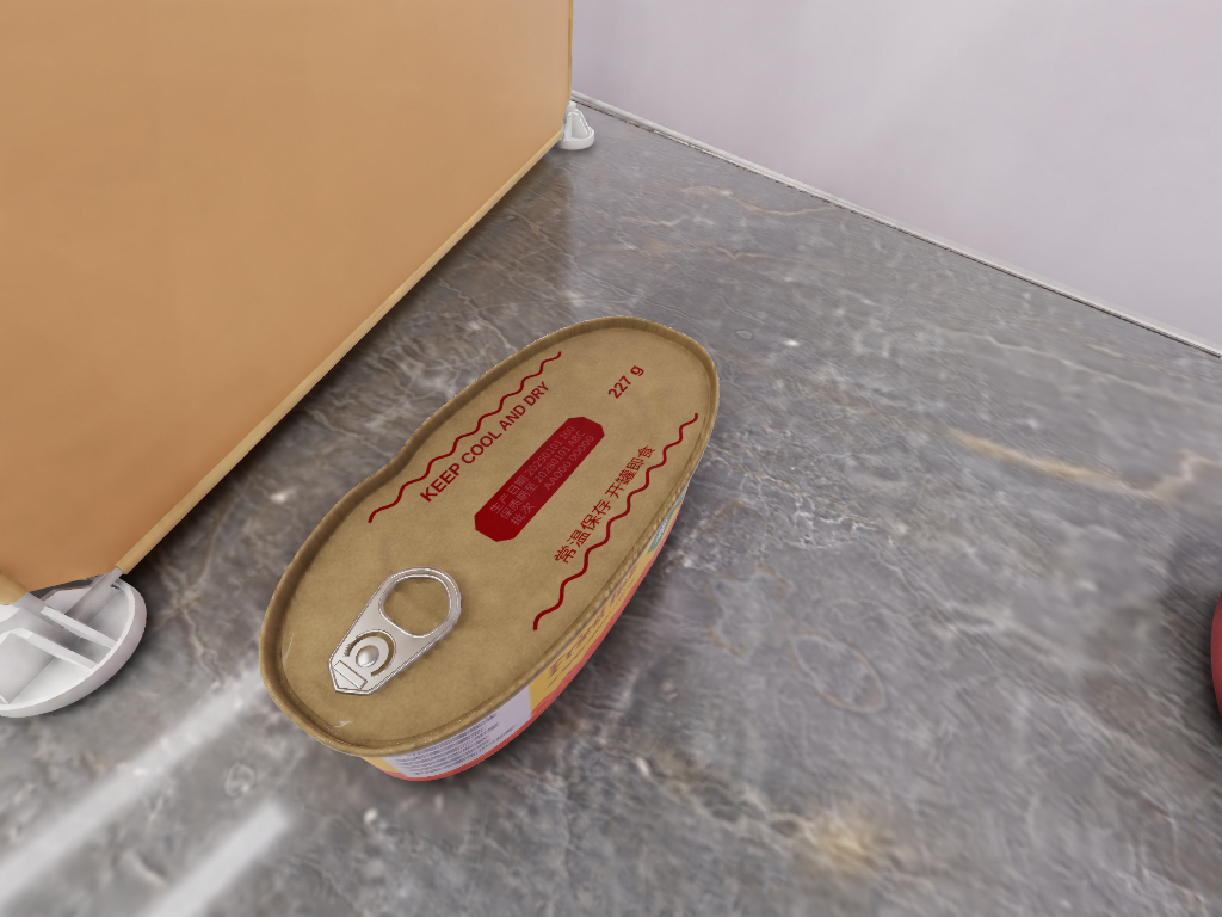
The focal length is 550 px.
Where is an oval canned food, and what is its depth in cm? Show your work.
Location: (548, 516)
Opposite edges: (325, 745), (672, 329)
Span in pixels = sqrt((672 - 325)^2 + (745 - 329)^2) = 542 px
Actual span ≈ 15.2 cm
Depth = focal length * actual span / span in pixels = 550 * 15.2 / 542 = 15.4 cm
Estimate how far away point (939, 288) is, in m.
0.309
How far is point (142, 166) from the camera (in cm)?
13.2
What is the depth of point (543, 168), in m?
0.371
